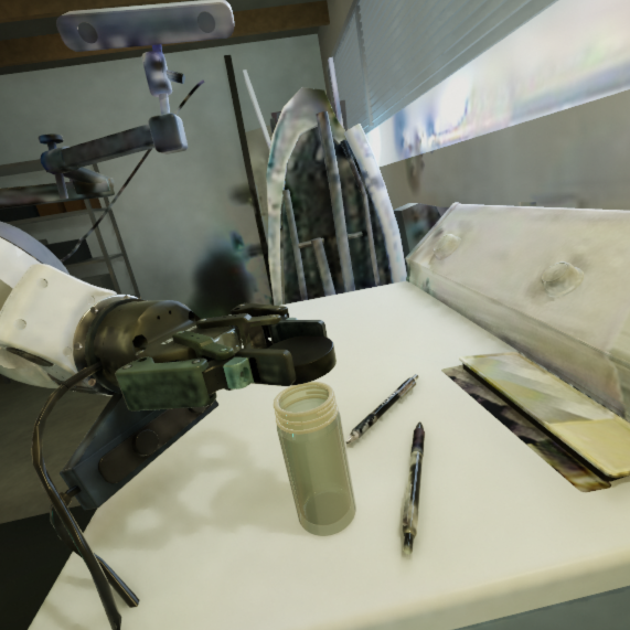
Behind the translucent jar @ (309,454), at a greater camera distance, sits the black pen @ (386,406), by 156 millimeters.
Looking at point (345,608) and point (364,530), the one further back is point (364,530).
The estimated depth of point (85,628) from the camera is 248 millimeters.
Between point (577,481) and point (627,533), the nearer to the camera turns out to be point (627,533).
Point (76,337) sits 297 millimeters from the camera.
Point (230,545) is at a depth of 287 millimeters.
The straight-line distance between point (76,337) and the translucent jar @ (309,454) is 201 millimeters.
